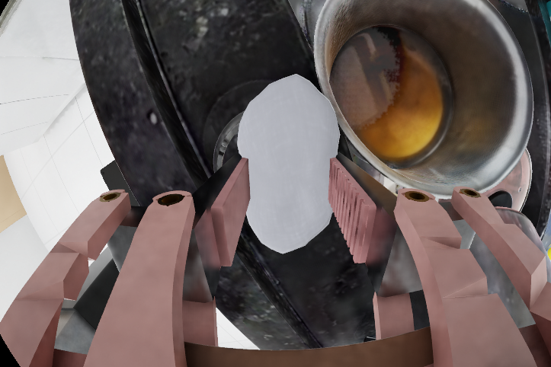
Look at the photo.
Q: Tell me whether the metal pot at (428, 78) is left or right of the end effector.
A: right
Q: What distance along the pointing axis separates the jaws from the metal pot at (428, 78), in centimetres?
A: 9.2
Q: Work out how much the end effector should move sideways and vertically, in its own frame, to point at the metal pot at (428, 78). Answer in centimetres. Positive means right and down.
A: (13.9, -6.5)
